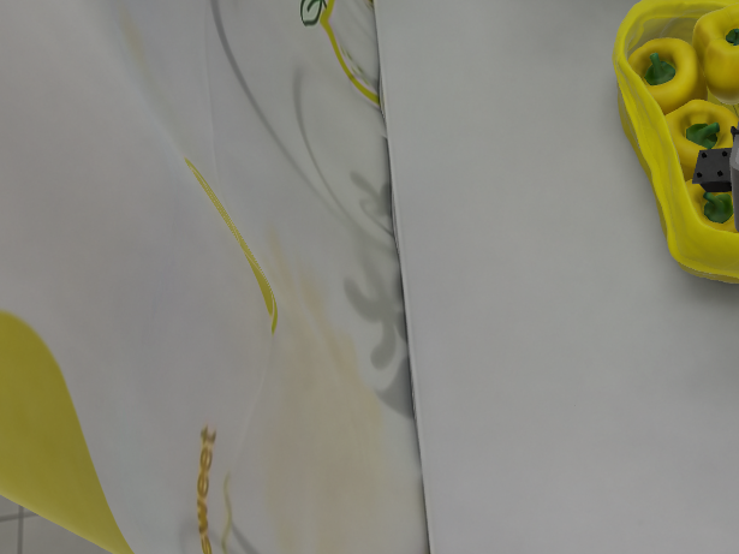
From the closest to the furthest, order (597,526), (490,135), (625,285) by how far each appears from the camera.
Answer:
(597,526), (625,285), (490,135)

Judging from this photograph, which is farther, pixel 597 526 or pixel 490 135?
pixel 490 135

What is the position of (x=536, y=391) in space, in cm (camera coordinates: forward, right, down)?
(112.5, 14.1, 9.6)

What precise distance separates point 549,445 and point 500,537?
0.281ft

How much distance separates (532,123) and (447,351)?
23.2 centimetres

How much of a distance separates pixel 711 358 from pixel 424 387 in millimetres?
243

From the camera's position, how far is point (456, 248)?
1197mm

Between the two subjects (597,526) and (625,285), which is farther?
(625,285)

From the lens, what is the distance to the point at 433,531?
110.2 centimetres

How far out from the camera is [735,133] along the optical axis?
0.83 metres

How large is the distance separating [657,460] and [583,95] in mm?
350

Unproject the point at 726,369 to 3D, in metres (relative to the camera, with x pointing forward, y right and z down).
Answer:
(1.090, 0.293, 0.076)

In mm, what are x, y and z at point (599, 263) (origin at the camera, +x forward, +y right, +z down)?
(1155, 199, -11)

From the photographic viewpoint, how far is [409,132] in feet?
4.12

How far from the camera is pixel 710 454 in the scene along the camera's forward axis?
1.07m

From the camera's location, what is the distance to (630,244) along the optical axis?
1154 millimetres

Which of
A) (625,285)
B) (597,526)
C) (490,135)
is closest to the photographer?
(597,526)

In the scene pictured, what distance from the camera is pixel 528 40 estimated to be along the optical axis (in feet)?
4.14

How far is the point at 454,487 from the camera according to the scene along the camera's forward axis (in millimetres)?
1111

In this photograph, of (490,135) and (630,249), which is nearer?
(630,249)

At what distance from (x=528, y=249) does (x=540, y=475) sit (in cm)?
20.4

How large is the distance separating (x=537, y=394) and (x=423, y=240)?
0.18 m

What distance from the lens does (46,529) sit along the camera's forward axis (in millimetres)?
2020
